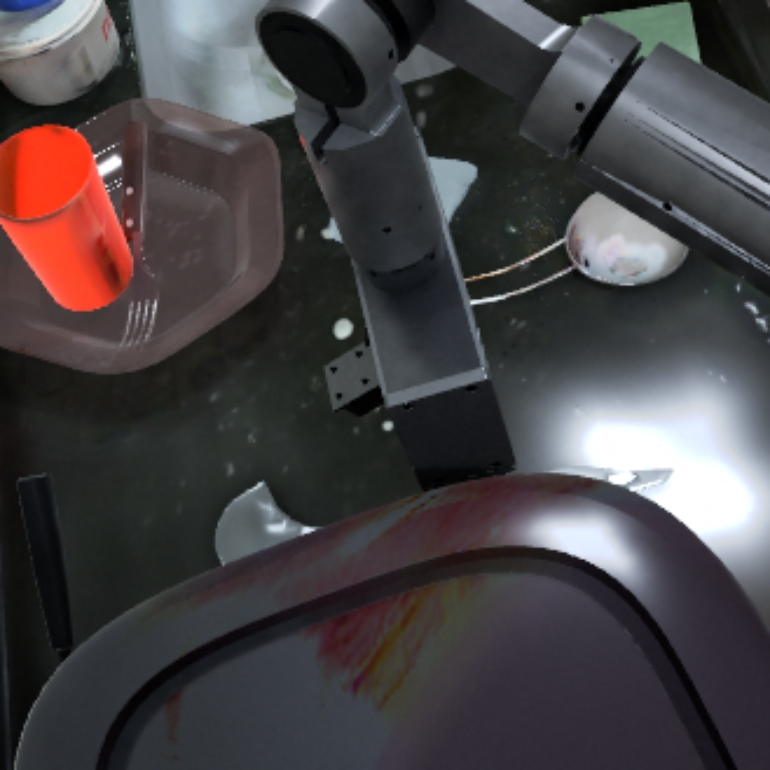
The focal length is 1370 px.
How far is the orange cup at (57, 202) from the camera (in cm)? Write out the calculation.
Actual size ≈ 12.9 cm
Edges: (12, 135), (119, 296)
Apparent size = √((119 - 12)² + (296 - 135)²) = 193 px
Depth = focal length · actual size / apparent size = 1370 · 12.9 / 193 = 91.6 cm
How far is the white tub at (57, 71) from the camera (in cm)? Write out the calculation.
Actual size ≈ 9.4 cm
Edges: (9, 91), (117, 35)
Apparent size = √((117 - 9)² + (91 - 35)²) = 122 px
Depth = focal length · actual size / apparent size = 1370 · 9.4 / 122 = 105.6 cm
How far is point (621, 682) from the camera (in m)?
0.446
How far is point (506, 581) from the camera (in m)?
0.474
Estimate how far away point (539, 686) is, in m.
0.451
